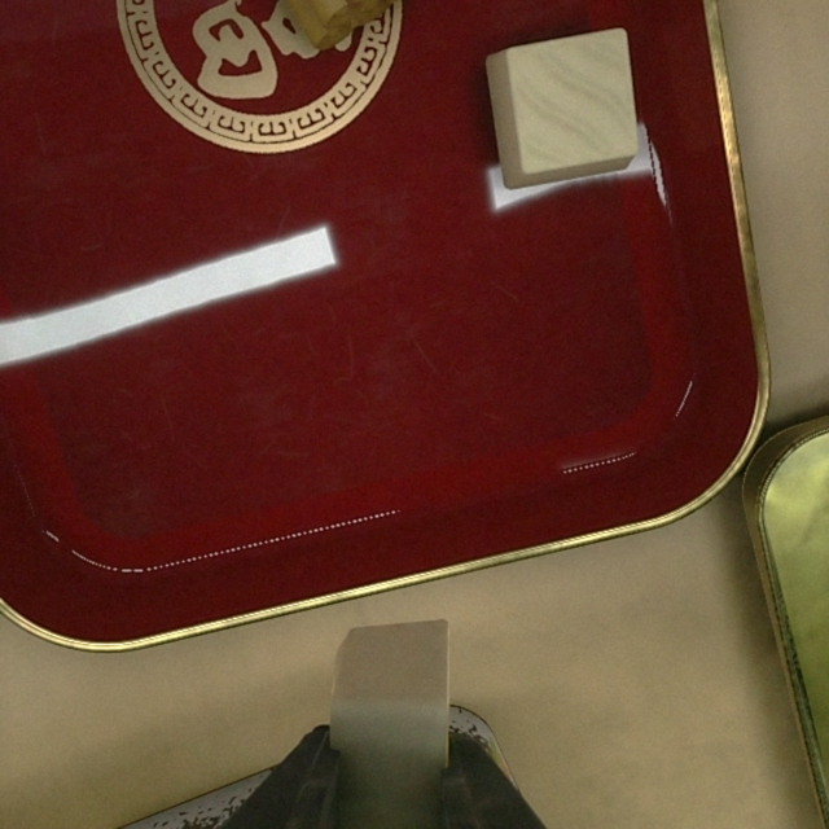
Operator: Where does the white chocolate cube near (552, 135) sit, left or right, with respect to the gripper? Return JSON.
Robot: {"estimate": "right"}
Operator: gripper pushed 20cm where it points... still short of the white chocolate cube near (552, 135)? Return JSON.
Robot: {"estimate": false}
